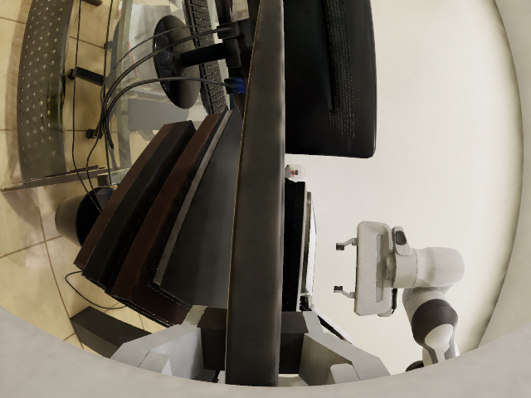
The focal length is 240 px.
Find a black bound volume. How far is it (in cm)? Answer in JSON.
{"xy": [254, 238], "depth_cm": 6.7}
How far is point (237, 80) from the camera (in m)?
0.444
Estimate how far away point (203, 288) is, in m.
0.280
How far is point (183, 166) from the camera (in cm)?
29.5
